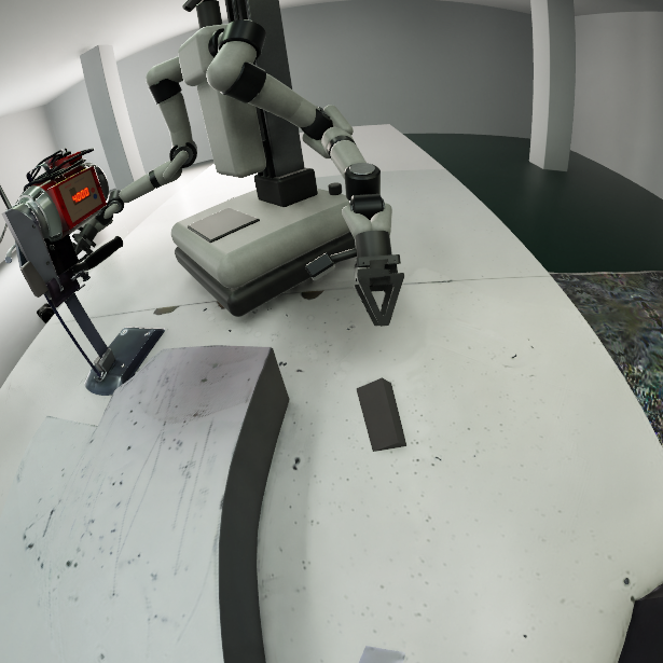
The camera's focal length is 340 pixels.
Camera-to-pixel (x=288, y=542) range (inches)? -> 17.0 in.
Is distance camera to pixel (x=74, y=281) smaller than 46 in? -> Yep.
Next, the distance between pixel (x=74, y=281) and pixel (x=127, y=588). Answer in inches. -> 25.2 in.
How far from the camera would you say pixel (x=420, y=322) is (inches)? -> 30.0 in.
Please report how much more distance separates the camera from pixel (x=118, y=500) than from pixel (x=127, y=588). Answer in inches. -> 3.5 in.
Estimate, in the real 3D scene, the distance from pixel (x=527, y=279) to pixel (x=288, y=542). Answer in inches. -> 34.8 in.
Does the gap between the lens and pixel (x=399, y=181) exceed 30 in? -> Yep.
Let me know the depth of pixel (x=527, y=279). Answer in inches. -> 33.3 in.
